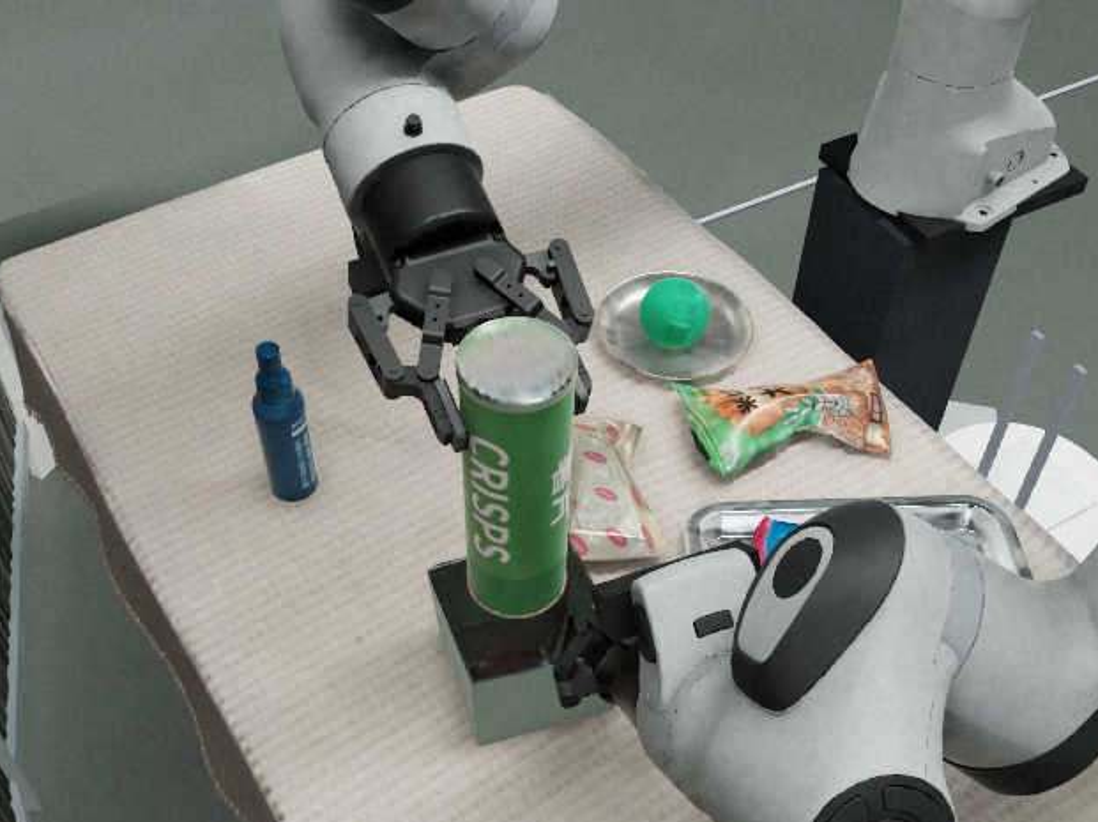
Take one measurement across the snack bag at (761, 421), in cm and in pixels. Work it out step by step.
Actual size ≈ 16.7 cm
Edges: (691, 431), (885, 406)
Apparent size = √((885 - 691)² + (431 - 406)²) = 196 px
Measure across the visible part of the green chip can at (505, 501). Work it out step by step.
Actual size ≈ 6.2 cm
Edges: (463, 501), (569, 501)
Apparent size = 569 - 463 = 106 px
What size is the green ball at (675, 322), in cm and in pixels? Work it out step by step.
Actual size ≈ 6.1 cm
Edges: (675, 277), (675, 348)
Apparent size = 348 - 277 = 71 px
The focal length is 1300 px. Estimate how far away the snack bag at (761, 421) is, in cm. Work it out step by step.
Distance from the camera = focal length × actual size / apparent size = 1300 × 16.7 / 196 = 110.8 cm
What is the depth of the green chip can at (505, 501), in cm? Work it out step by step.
Distance from the camera = focal length × actual size / apparent size = 1300 × 6.2 / 106 = 76.0 cm
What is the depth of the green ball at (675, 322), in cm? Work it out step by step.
Distance from the camera = focal length × actual size / apparent size = 1300 × 6.1 / 71 = 111.7 cm
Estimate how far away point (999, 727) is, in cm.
59.2
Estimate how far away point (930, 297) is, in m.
1.33
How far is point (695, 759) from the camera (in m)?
0.63
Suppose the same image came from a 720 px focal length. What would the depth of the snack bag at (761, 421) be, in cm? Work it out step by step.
Distance from the camera = focal length × actual size / apparent size = 720 × 16.7 / 196 = 61.3 cm
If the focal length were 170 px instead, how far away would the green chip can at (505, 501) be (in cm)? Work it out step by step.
Distance from the camera = focal length × actual size / apparent size = 170 × 6.2 / 106 = 9.9 cm
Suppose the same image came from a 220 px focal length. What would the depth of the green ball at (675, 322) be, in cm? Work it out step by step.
Distance from the camera = focal length × actual size / apparent size = 220 × 6.1 / 71 = 18.9 cm
